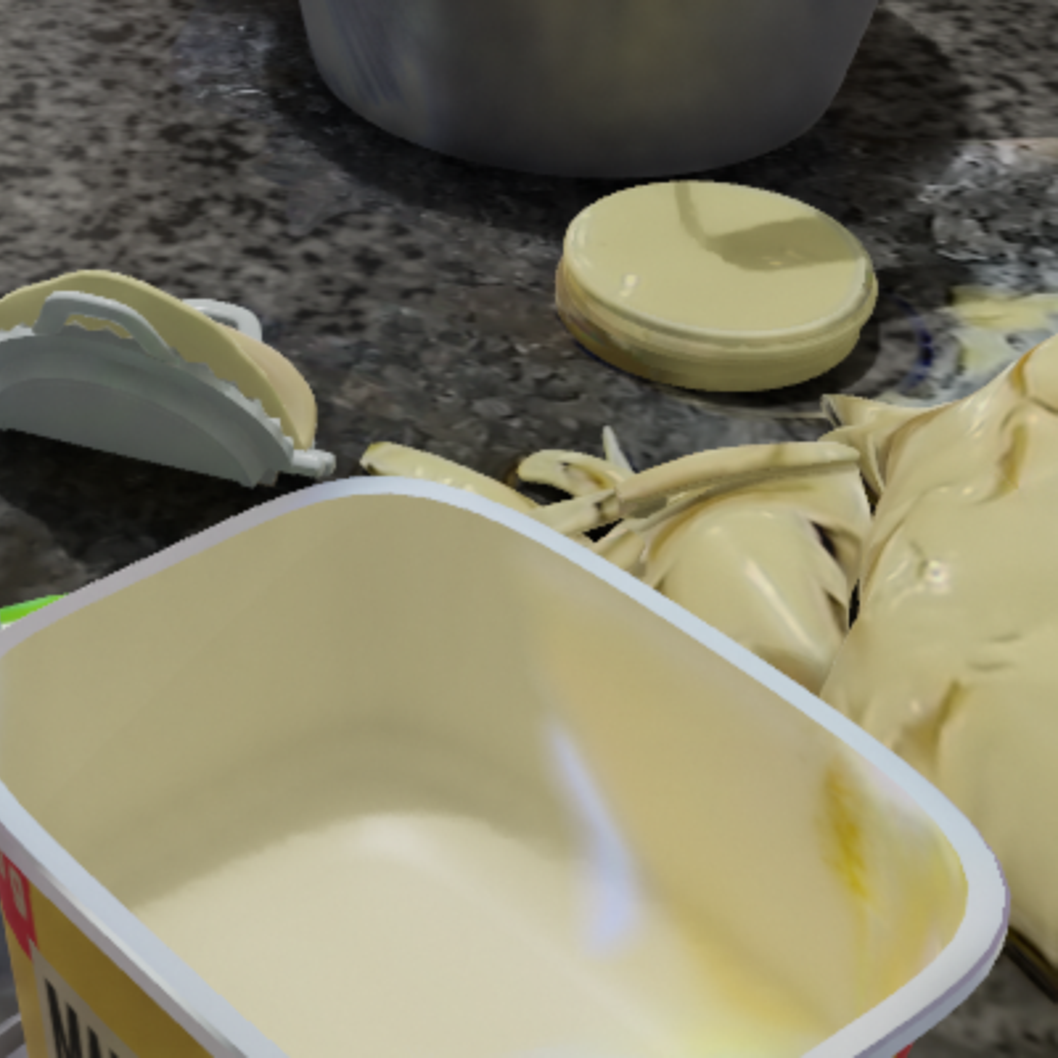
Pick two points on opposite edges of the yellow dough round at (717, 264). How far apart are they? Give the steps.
Actual span ≈ 7.4 cm
Edges: (566, 264), (872, 264)
Apparent span = 872 - 566 = 306 px
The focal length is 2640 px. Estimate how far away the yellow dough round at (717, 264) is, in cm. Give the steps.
Depth = focal length * actual span / apparent span = 2640 * 7.4 / 306 = 63.8 cm
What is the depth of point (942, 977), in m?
0.325
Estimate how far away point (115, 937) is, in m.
0.329
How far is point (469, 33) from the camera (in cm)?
67.2
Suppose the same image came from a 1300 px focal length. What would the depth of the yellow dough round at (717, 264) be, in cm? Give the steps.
Depth = focal length * actual span / apparent span = 1300 * 7.4 / 306 = 31.4 cm
